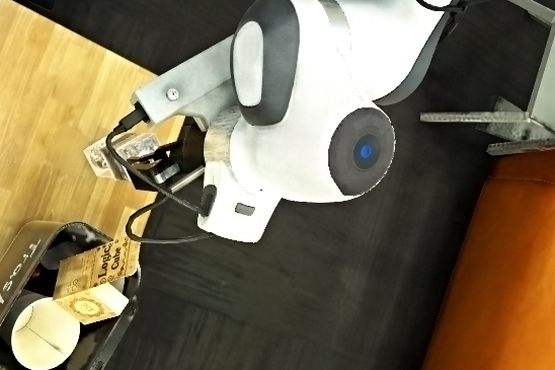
**Is the tan box at column 90, row 296 small enough across to fit a 0.1 m opening?**
yep

**Which of the tan box at column 90, row 296 or the small light grey table at column 548, row 91 is the shorter distance from the camera?**
the tan box

**how far away is the tan box at column 90, row 296 from the small light grey table at column 548, row 91
Round it.**
approx. 1.7 m

